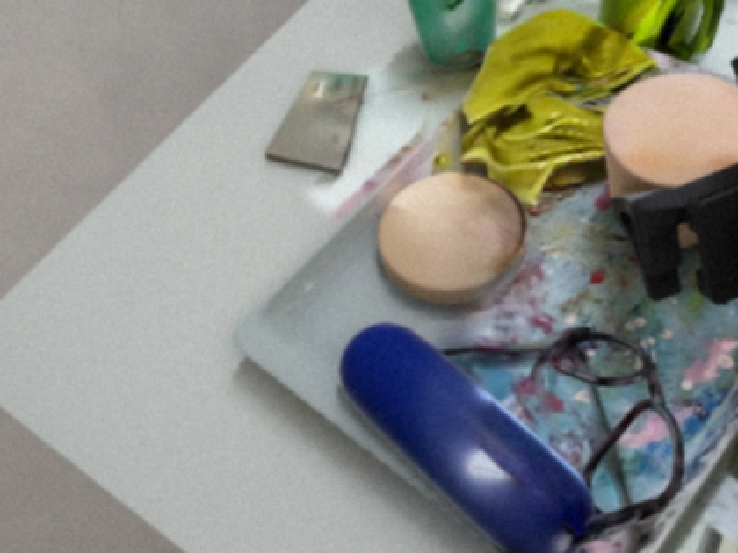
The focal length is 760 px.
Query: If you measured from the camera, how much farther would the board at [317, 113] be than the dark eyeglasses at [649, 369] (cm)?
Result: 24.2 centimeters
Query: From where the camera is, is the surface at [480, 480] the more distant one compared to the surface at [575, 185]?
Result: No
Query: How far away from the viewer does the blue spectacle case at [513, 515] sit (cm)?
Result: 39.5 centimeters
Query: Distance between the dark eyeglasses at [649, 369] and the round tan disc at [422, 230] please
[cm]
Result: 19.0 centimeters
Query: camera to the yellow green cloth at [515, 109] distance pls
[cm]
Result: 59.6 centimeters
